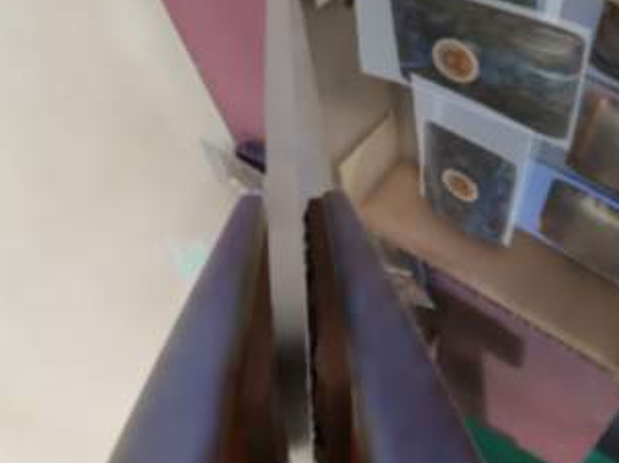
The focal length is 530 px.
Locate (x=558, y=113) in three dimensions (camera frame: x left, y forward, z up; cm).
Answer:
(-15.8, 30.8, 7.4)

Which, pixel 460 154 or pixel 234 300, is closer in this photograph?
pixel 234 300

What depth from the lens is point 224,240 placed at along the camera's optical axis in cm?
6.3

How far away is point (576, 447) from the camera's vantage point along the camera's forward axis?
0.791 m

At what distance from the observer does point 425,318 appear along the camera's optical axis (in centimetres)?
82.4

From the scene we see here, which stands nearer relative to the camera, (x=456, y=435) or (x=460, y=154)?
(x=456, y=435)

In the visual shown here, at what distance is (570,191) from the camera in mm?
385

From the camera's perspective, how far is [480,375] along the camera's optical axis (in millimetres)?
845

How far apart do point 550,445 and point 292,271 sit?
1015 mm

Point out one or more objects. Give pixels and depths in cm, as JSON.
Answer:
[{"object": "snack bag", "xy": [476, 175], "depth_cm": 40.1}]

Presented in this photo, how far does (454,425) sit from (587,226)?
0.418 meters

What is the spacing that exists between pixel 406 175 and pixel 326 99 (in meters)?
0.157

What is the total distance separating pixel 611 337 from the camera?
16.05 inches

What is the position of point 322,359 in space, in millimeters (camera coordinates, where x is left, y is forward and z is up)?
(-1, 41, -10)

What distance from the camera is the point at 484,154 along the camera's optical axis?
383 mm

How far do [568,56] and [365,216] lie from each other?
271mm

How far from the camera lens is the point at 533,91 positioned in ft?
0.997
